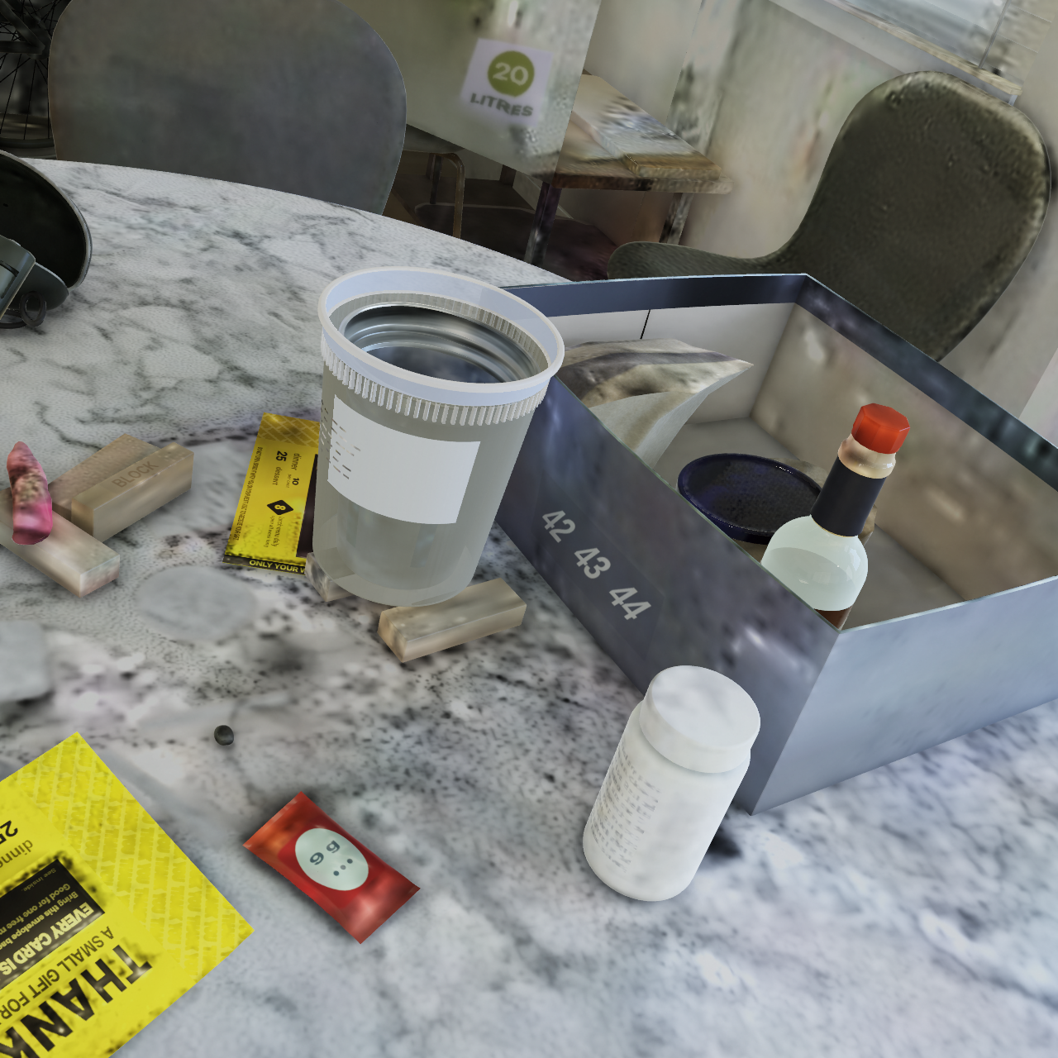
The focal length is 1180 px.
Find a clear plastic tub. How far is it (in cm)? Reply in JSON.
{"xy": [413, 479], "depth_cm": 53.9}
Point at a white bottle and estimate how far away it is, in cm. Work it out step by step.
Position in the image: (653, 835)
Endpoints: (602, 783), (713, 834)
Size in pixels = √((713 - 602)² + (834 - 783)²) = 122 px
Actual size ≈ 5.0 cm
Distance from the camera = focal length × actual size / size in pixels = 1180 × 5.0 / 122 = 48.4 cm
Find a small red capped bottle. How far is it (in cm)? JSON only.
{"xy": [819, 576], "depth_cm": 54.5}
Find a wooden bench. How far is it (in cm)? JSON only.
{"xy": [645, 150], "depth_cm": 227.7}
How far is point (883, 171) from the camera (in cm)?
190.6
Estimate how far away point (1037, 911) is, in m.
0.548
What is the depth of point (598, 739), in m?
0.572
